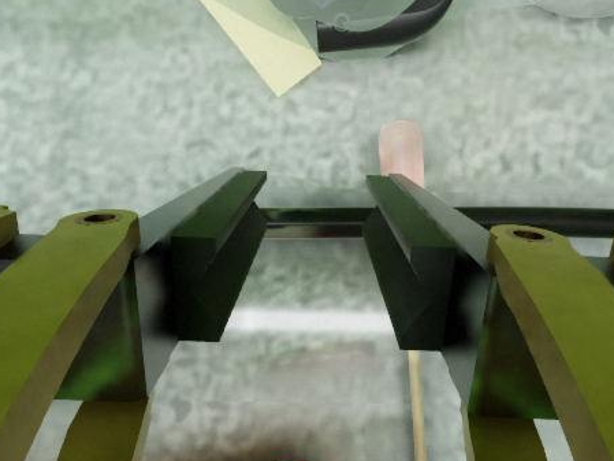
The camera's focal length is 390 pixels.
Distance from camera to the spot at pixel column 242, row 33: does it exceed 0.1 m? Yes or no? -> Yes
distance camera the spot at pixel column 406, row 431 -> 0.183 m
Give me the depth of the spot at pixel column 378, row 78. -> 0.197 m
